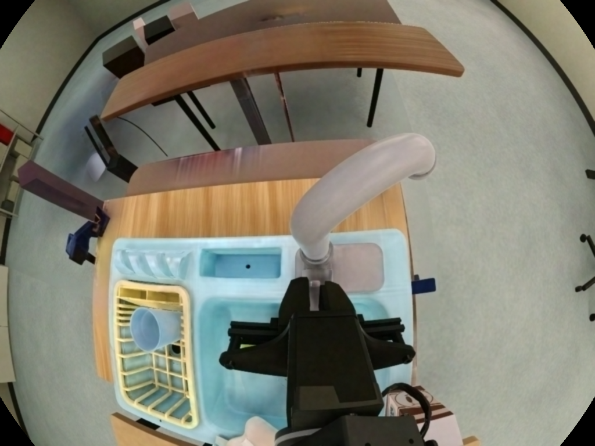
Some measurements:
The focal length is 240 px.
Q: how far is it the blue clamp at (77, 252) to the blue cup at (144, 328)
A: around 27 cm
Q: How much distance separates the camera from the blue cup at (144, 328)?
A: around 22 cm
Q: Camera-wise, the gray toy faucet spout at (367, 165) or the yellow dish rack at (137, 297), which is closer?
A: the gray toy faucet spout
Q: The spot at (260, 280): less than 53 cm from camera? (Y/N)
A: Y
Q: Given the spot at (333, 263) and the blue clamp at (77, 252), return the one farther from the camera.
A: the blue clamp at (77, 252)
